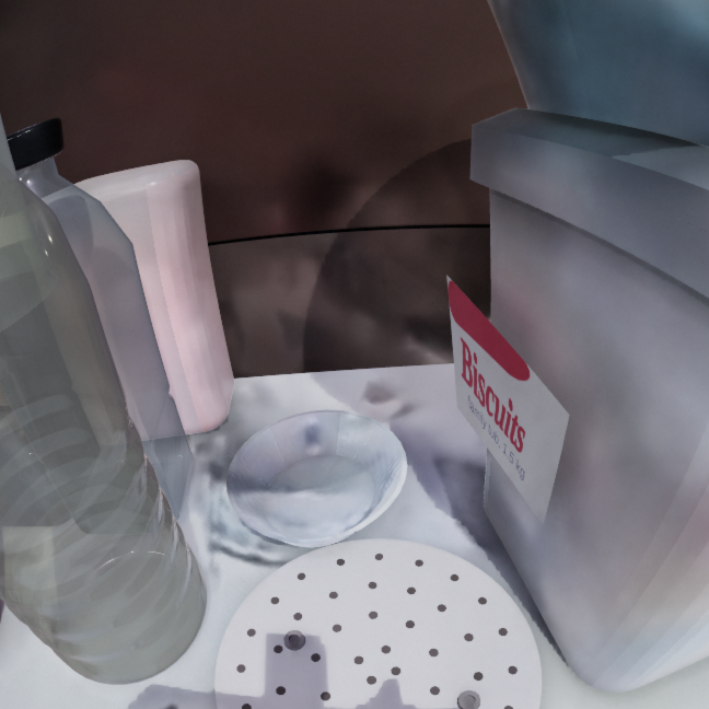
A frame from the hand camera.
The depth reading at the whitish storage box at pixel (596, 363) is 15.2 cm.
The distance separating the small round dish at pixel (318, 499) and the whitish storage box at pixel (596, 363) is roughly 20.7 cm.
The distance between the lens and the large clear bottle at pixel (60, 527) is 13.9 cm.
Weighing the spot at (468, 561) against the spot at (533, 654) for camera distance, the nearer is the spot at (533, 654).
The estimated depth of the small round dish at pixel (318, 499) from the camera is 30.3 cm.
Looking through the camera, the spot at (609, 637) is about 15.7 cm away.
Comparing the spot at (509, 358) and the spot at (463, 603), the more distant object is the spot at (463, 603).
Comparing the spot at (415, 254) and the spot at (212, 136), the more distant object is the spot at (415, 254).
